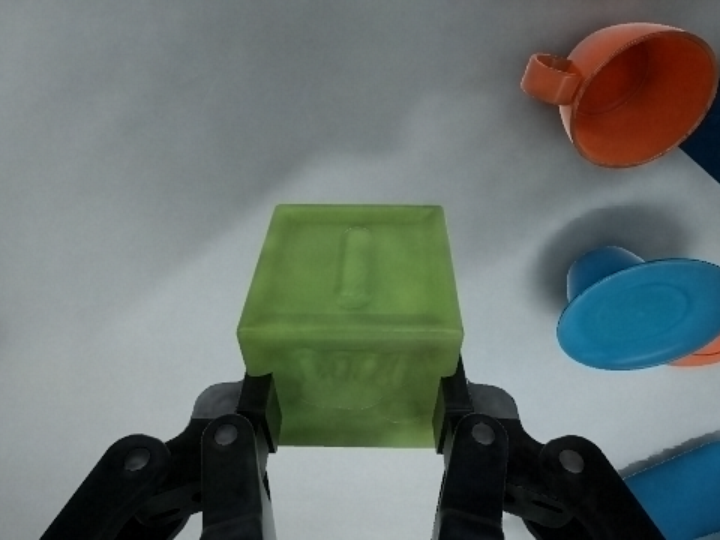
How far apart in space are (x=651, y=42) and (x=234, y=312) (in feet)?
0.973

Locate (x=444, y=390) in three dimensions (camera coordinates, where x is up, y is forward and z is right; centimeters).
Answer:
(-3.0, 11.4, 2.1)

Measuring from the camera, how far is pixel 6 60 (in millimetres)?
229

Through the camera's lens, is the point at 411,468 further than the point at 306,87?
Yes

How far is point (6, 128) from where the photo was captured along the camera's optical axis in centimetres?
25.2

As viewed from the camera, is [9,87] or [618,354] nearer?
[9,87]

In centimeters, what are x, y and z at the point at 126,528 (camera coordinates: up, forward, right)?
(-6.0, 10.7, -5.4)

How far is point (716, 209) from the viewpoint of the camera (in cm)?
27.9

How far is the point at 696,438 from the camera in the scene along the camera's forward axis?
0.454 metres

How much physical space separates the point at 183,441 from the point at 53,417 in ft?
1.410

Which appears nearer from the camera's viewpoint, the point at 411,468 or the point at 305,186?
the point at 305,186

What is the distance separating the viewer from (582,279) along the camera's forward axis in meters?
0.285

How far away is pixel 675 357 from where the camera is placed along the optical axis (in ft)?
0.955

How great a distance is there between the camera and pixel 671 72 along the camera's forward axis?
0.691 ft

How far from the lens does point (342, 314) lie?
11.5cm

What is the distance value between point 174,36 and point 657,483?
22.55 inches

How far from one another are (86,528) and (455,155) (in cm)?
23.0
